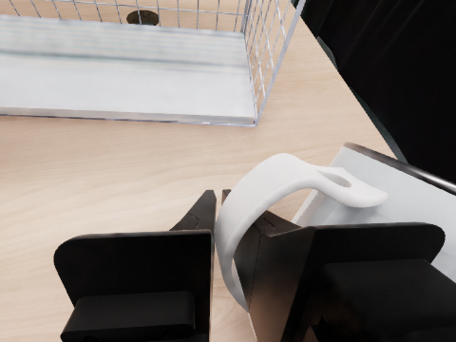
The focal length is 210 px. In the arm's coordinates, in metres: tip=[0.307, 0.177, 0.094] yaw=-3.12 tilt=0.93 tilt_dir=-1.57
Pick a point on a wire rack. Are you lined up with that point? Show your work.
Wire rack: pixel (61, 68)
Spot straight below the gripper: (206, 237)
Offset right in the picture ≈ -0.154 m
Offset up in the picture ≈ 0.193 m
Picture right, in the arm's axes = (cos(yaw), sin(yaw)) = (cos(-3.12), sin(-3.12)) = (-1.000, -0.022)
Picture up, in the arm's axes = (-sin(yaw), cos(yaw)) = (0.022, -1.000)
Move = offset right · picture right + offset up · picture up = -0.154 · (-1.000, -0.022) + 0.193 · (0.022, -1.000) = (0.158, -0.190) m
New position = tip + move = (0.307, 0.177) + (0.158, -0.190) = (0.465, -0.013) m
Distance to move = √(0.158² + (-0.190)²) = 0.247 m
Lined up (within 0.02 m)? 0.247 ≥ 0.02, so no
